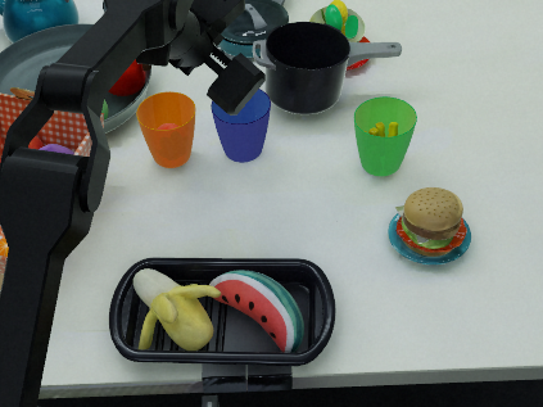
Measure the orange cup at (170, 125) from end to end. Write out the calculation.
Actual size ≈ 9.9 cm
Edge pixels: (159, 92), (183, 164)
Apparent size = √((183 − 159)² + (164 − 92)²) = 76 px
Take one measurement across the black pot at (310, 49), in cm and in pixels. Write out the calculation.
Actual size ≈ 12.1 cm
Edge pixels: (327, 24), (327, 110)
Apparent size = 110 − 24 = 86 px
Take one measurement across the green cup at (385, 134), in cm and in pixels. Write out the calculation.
Actual size ≈ 10.0 cm
Edge pixels: (385, 96), (385, 175)
Apparent size = 175 − 96 = 79 px
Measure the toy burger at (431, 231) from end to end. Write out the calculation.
Actual size ≈ 8.1 cm
Edge pixels: (431, 187), (431, 256)
Apparent size = 256 − 187 = 69 px
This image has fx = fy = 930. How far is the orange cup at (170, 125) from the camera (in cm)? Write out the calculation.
Depth = focal length × actual size ÷ apparent size = 930 × 9.9 ÷ 76 = 121.1 cm
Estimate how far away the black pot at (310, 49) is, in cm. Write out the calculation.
Depth = focal length × actual size ÷ apparent size = 930 × 12.1 ÷ 86 = 130.8 cm
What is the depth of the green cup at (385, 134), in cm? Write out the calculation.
Depth = focal length × actual size ÷ apparent size = 930 × 10.0 ÷ 79 = 117.7 cm
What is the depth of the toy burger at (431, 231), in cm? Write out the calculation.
Depth = focal length × actual size ÷ apparent size = 930 × 8.1 ÷ 69 = 109.2 cm
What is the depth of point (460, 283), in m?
1.09
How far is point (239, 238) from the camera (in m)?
1.17
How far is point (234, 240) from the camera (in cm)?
116.4
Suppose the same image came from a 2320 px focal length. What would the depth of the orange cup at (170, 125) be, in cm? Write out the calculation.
Depth = focal length × actual size ÷ apparent size = 2320 × 9.9 ÷ 76 = 302.2 cm
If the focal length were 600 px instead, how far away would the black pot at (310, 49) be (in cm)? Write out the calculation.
Depth = focal length × actual size ÷ apparent size = 600 × 12.1 ÷ 86 = 84.4 cm
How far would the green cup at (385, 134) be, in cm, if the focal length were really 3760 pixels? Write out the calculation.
Depth = focal length × actual size ÷ apparent size = 3760 × 10.0 ÷ 79 = 475.9 cm
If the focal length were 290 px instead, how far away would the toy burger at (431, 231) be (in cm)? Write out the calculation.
Depth = focal length × actual size ÷ apparent size = 290 × 8.1 ÷ 69 = 34.0 cm
